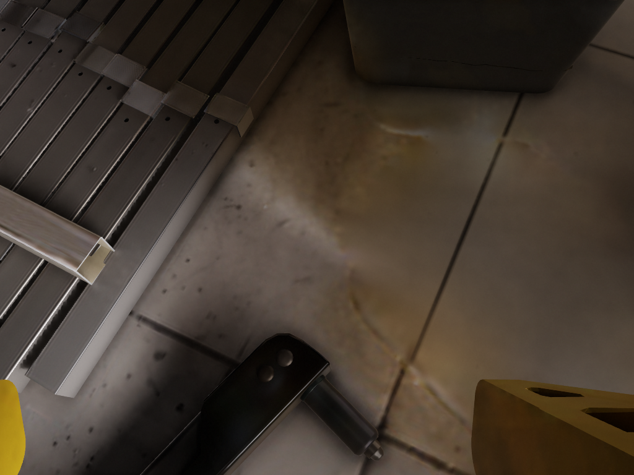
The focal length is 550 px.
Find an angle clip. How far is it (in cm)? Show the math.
Position in the image: (148, 96)
Edge pixels: (128, 89), (161, 108)
Span in the image = √((161 − 128)² + (108 − 89)²) = 38 px
Physical span ≈ 2.6 cm
Depth = focal length × physical span / span in the image = 550 × 2.6 / 38 = 37.6 cm
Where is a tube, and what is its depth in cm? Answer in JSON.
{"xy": [66, 239], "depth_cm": 31.4}
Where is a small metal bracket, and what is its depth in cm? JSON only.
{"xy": [18, 13], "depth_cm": 40.5}
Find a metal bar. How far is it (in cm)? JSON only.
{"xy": [59, 62], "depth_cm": 38.8}
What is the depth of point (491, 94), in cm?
38.3
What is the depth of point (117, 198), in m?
0.35
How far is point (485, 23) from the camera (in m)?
0.32
